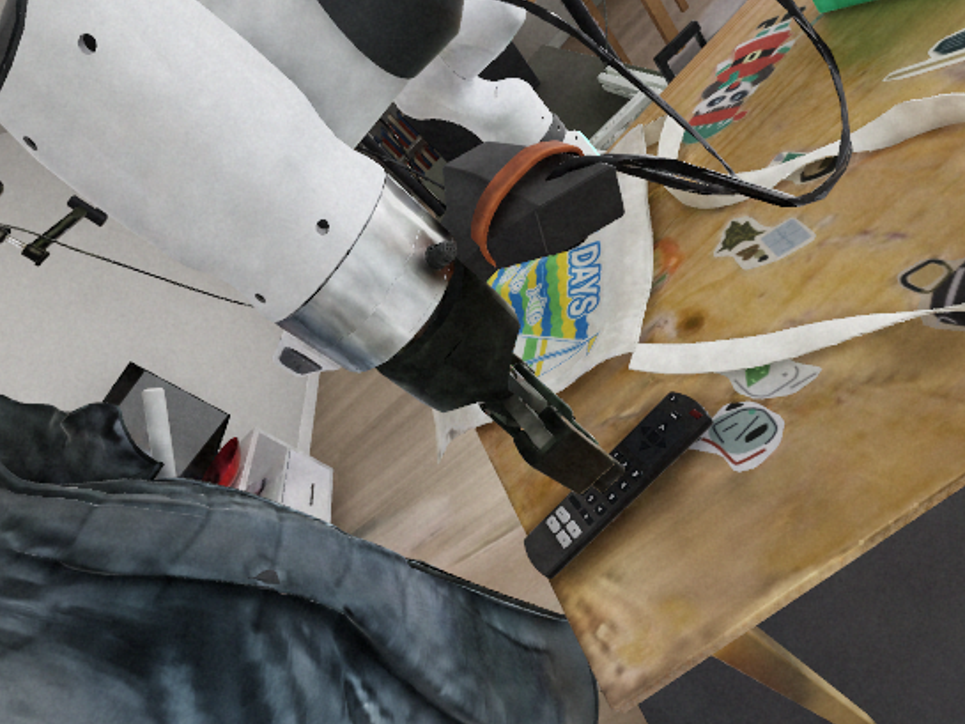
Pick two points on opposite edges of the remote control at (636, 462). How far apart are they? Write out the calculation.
True span ≈ 16.0 cm
Edges: (533, 566), (697, 401)
Span in the image = √((697 − 533)² + (566 − 401)²) = 233 px
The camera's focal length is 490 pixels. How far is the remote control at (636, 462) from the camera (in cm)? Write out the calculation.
Depth = focal length × true span ÷ span in the image = 490 × 16.0 ÷ 233 = 33.6 cm
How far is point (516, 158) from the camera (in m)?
0.218
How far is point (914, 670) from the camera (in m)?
0.560
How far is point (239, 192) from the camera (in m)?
0.174
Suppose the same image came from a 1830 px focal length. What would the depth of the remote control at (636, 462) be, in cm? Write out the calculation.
Depth = focal length × true span ÷ span in the image = 1830 × 16.0 ÷ 233 = 125.7 cm
